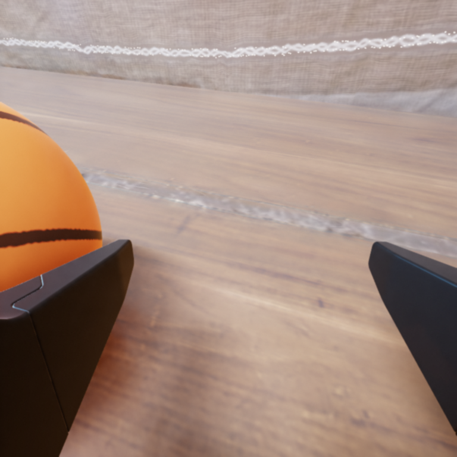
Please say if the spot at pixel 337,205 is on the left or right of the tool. Right.
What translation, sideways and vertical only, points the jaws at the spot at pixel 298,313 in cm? Right 2.8 cm and down 5.1 cm.
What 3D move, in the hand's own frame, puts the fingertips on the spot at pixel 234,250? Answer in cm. Left 0.5 cm, down 3.9 cm and forward 7.3 cm.
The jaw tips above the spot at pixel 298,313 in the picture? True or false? True.
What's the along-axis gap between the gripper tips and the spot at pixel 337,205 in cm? About 11.9 cm.
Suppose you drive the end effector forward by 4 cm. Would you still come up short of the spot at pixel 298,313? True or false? False.
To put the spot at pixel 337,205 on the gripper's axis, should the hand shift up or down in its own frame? Down.
